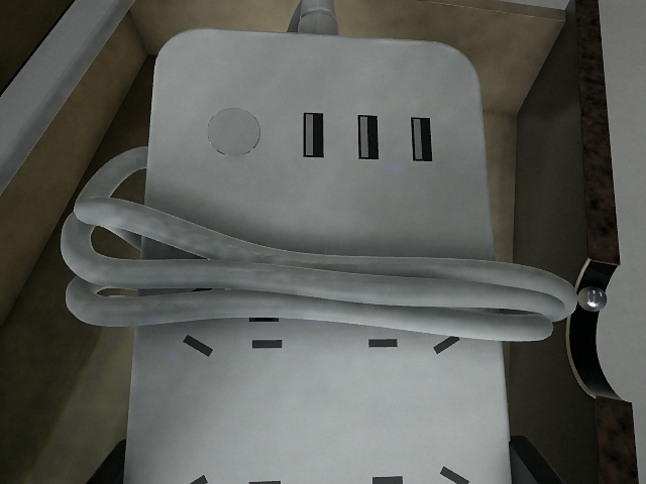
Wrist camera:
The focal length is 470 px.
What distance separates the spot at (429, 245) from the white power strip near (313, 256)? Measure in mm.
30 millimeters
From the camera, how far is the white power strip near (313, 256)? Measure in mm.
101 millimeters
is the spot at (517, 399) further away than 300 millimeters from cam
no
